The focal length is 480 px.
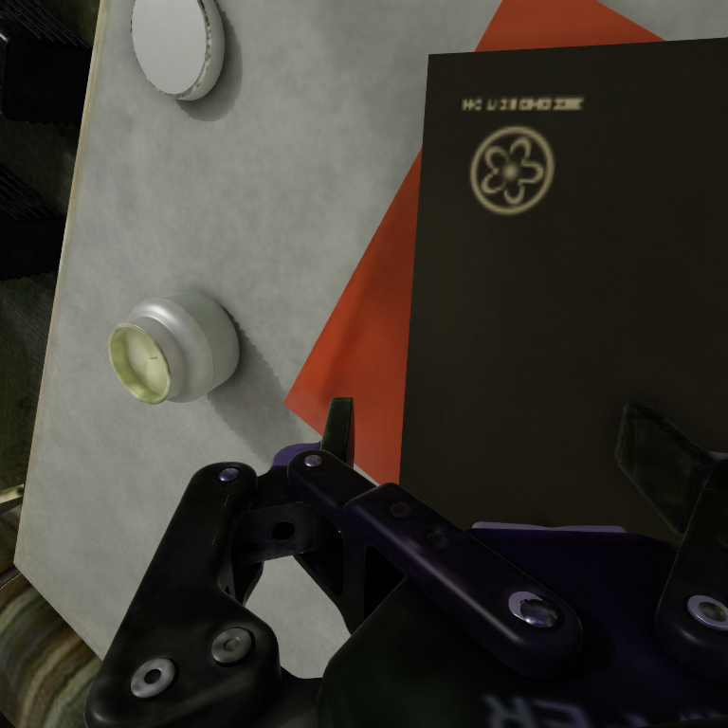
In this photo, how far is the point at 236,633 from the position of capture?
0.067m

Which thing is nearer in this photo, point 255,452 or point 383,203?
point 383,203

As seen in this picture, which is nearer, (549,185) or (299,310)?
(549,185)

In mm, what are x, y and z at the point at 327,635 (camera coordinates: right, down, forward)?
(-34, 251, 445)

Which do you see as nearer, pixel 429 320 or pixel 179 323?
pixel 429 320

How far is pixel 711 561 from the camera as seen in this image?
7.6cm

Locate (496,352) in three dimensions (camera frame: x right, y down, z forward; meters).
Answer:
(0.050, -0.004, 0.182)

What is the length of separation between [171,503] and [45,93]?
811 millimetres

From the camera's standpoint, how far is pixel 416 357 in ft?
0.652

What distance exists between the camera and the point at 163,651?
0.066 meters

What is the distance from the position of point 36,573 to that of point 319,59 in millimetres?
828

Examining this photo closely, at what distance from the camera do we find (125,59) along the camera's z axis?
0.320m

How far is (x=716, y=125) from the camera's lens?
13.1 cm

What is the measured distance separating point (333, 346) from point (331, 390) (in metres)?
0.028

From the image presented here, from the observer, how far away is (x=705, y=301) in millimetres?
145

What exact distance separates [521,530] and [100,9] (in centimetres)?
40.0

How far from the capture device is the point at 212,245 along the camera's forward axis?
1.122ft
